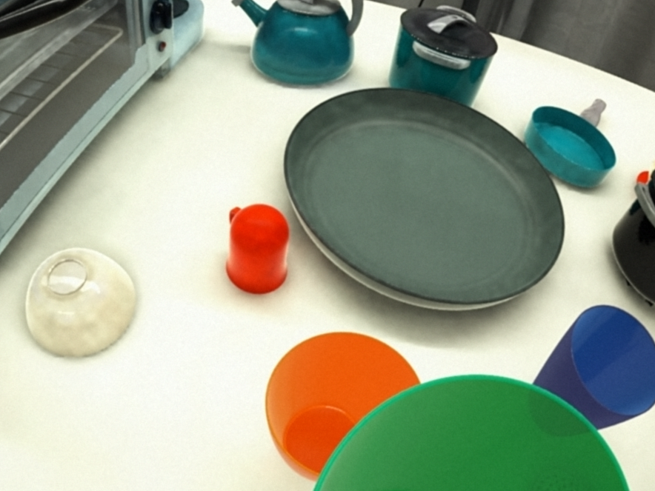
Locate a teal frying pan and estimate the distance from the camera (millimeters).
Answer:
(559,150), 509 millimeters

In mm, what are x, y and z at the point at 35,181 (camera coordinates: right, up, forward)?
(-215, 45, 311)

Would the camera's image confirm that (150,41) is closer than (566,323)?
No

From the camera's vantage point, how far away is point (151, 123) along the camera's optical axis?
0.438 metres

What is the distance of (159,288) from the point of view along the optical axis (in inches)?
13.07

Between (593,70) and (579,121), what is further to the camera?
(593,70)

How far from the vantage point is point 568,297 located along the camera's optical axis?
384 millimetres

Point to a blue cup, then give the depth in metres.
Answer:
(628, 383), 0.284 metres

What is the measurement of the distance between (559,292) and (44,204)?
1.457 feet

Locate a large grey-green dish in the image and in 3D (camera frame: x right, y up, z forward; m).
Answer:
(425, 175), at (0.091, 0.064, 0.439)

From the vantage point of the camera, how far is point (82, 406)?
269mm

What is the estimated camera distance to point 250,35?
22.31 inches

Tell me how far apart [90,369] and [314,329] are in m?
0.155

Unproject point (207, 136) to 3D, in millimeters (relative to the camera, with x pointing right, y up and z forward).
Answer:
(-113, 102, 437)

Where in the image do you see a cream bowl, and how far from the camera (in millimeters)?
(70, 312), 273 millimeters

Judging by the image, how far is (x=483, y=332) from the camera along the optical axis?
35.1cm

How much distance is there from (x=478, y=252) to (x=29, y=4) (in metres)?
0.378

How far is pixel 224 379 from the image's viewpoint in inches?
11.80

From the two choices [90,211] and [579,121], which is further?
[579,121]

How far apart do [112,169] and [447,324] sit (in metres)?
0.308

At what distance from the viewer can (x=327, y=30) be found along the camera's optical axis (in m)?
0.475
